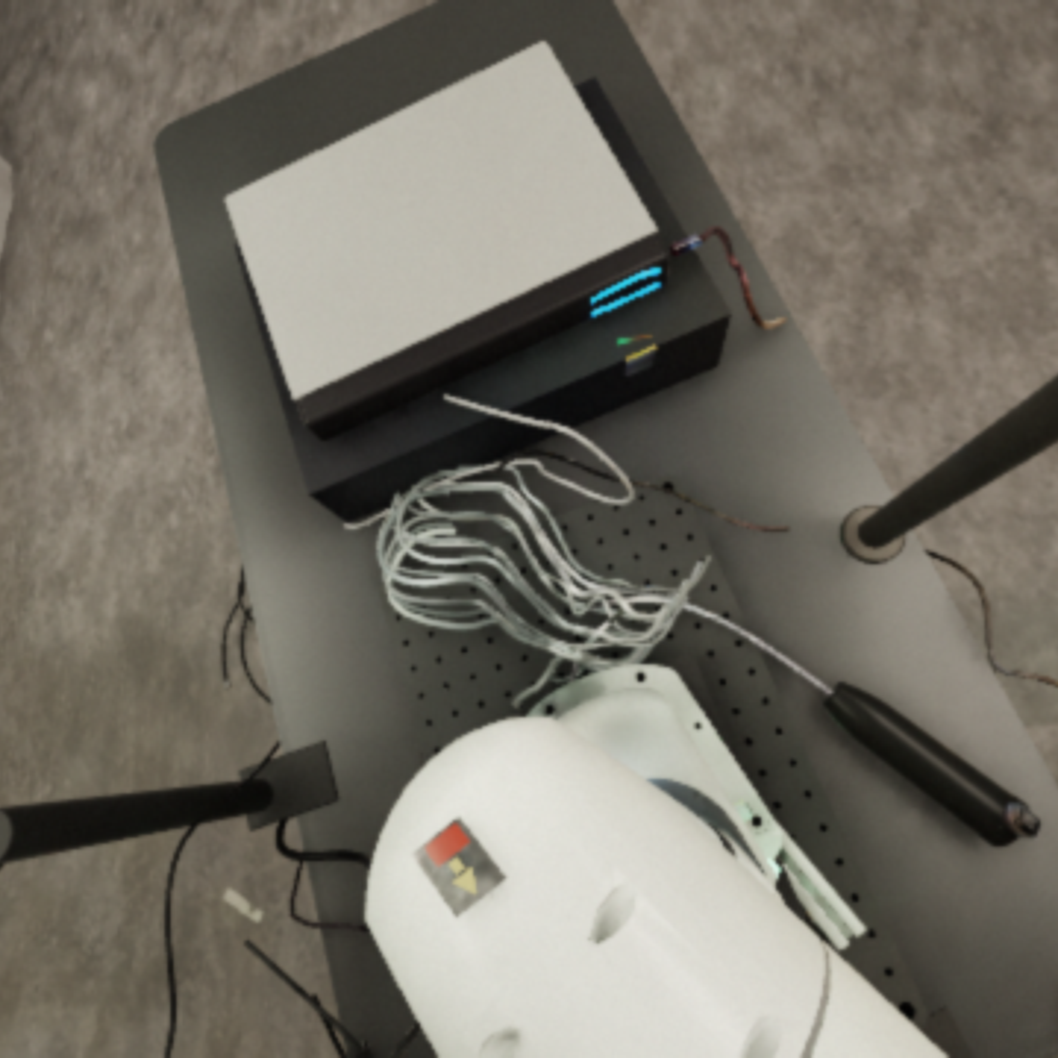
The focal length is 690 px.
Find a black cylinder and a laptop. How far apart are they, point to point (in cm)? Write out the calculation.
Black cylinder: at (853, 706), depth ~ 54.2 cm
Laptop: at (427, 277), depth ~ 60.5 cm
Offset across the image ~ 49.3 cm
Depth offset = 60.5 - 54.2 = 6.3 cm
Total distance = sqrt(offset across the image**2 + depth offset**2) = sqrt(49.3**2 + 6.3**2) = 49.7 cm
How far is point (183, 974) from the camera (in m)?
1.447
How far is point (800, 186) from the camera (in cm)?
167.6
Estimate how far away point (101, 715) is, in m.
1.656
